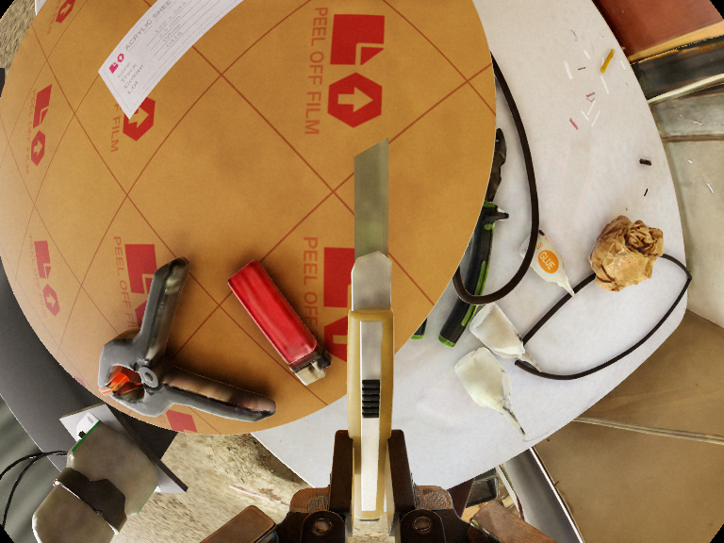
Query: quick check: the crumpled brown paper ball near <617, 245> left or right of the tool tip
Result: right
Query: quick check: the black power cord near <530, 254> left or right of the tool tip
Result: right
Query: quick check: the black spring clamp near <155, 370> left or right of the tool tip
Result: left
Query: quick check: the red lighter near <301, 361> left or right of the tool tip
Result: left
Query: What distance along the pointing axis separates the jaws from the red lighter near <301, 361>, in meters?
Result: 0.062
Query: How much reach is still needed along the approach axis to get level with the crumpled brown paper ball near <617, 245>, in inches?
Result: 4.3
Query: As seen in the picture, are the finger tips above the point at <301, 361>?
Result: no
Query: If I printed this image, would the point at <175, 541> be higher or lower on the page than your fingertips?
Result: lower
